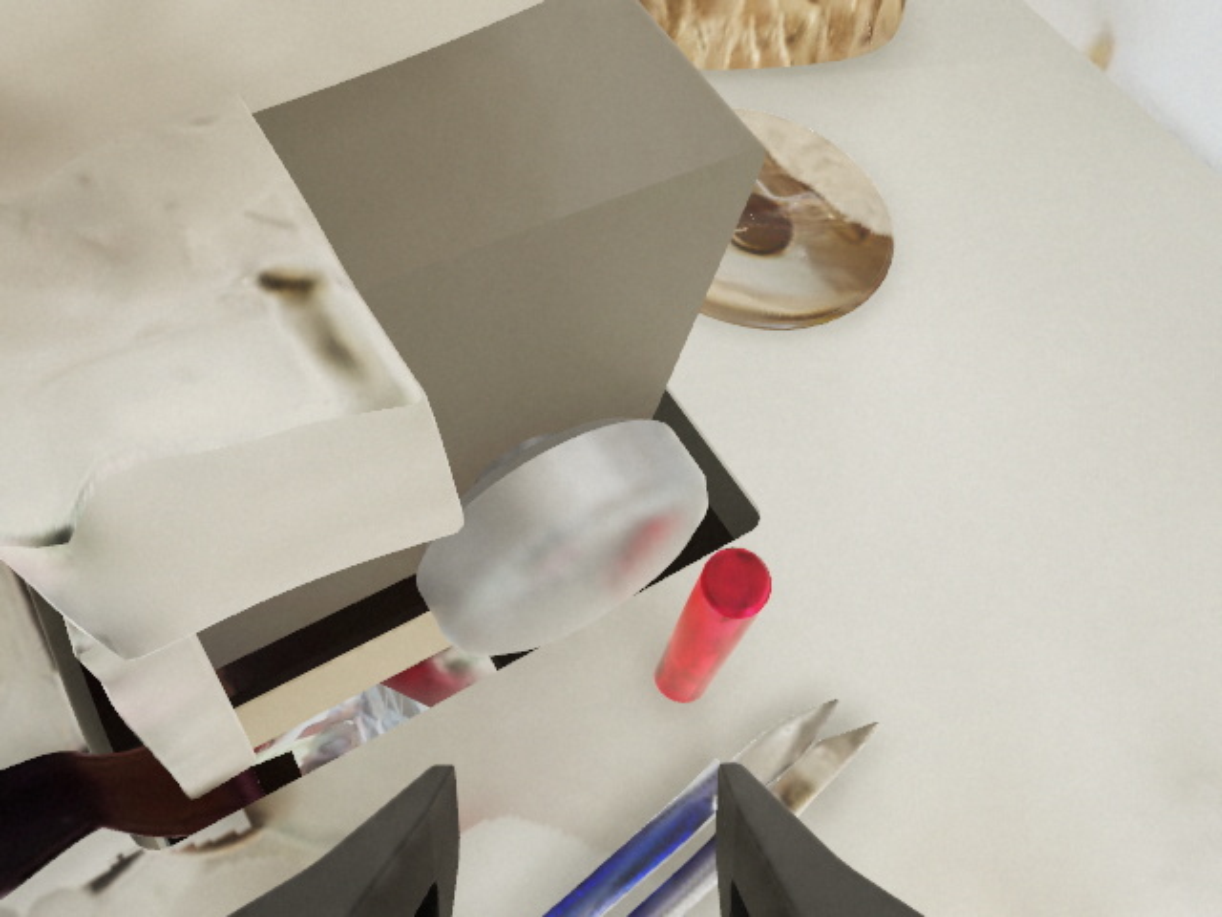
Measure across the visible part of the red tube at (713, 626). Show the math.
Physical size ≈ 1.3 cm
Edges: (681, 610), (740, 640)
Size in the image = sqrt((740 - 681)^2 + (640 - 610)^2) = 66 px
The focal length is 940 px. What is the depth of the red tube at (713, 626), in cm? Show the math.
Depth = focal length * physical size / size in the image = 940 * 1.3 / 66 = 18.5 cm
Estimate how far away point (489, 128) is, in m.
0.16
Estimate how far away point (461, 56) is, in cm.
17.0
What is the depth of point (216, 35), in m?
0.12
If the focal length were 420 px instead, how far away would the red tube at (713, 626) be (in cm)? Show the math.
Depth = focal length * physical size / size in the image = 420 * 1.3 / 66 = 8.3 cm
